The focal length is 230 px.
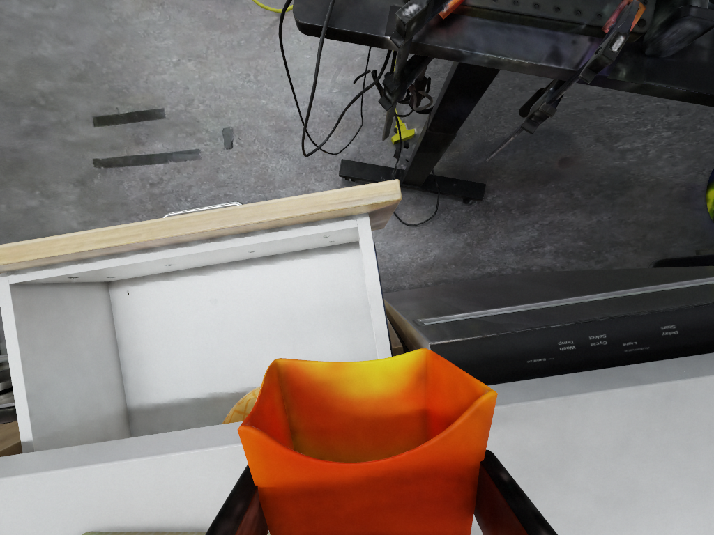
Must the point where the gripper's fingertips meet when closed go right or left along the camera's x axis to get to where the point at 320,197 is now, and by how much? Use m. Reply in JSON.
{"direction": "left", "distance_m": 0.038}

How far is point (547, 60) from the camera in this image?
0.965ft

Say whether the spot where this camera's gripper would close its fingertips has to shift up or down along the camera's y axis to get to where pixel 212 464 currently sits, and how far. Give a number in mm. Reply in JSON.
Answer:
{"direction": "down", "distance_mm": 70}

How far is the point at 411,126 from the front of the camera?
1044 mm

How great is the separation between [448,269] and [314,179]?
0.73 meters

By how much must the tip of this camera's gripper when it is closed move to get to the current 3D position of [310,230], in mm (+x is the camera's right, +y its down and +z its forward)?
(-53, -111, 149)

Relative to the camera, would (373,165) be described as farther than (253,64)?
No

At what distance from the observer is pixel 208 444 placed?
17.3 centimetres

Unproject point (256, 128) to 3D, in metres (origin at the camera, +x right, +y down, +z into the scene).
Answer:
(-0.458, -0.636, 1.056)

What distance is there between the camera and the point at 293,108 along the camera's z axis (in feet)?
3.46

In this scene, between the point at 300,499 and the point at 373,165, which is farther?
the point at 373,165

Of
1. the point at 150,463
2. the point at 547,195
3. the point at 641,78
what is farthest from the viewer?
the point at 547,195

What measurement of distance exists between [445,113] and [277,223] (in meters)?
0.51

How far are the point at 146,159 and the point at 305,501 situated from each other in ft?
4.89

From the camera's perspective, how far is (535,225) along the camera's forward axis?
1.03 m

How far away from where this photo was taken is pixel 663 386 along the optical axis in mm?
163

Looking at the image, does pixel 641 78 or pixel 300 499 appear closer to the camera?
pixel 300 499

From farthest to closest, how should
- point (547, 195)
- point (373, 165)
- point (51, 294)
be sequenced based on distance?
1. point (547, 195)
2. point (373, 165)
3. point (51, 294)

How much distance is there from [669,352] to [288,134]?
124.2 cm

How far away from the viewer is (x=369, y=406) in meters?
0.10

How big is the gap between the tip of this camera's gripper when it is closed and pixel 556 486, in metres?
0.18

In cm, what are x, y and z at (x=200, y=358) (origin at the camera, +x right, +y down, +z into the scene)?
(-22.5, 13.1, 33.1)

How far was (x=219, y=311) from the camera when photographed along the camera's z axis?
1.087 ft

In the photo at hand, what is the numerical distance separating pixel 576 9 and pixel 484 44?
4.34 inches

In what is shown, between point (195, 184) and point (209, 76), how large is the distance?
0.50 metres

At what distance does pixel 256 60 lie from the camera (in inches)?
41.68

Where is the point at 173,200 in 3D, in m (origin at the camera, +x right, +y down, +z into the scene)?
(-0.840, -0.309, 1.059)
